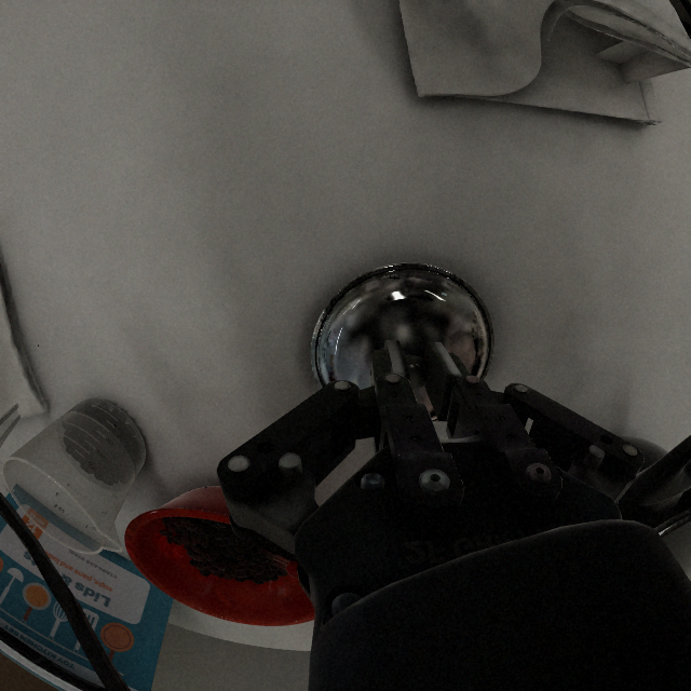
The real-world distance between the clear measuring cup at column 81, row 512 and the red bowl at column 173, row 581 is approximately 0.10 m.
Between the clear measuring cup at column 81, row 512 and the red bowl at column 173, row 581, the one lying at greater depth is the red bowl.
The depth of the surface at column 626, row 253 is 0.17 m.
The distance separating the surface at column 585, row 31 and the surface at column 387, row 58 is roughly 0.13 m.
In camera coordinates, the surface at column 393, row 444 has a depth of 0.08 m.
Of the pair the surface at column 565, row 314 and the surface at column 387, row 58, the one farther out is the surface at column 565, row 314.
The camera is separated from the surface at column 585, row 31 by 0.11 m.
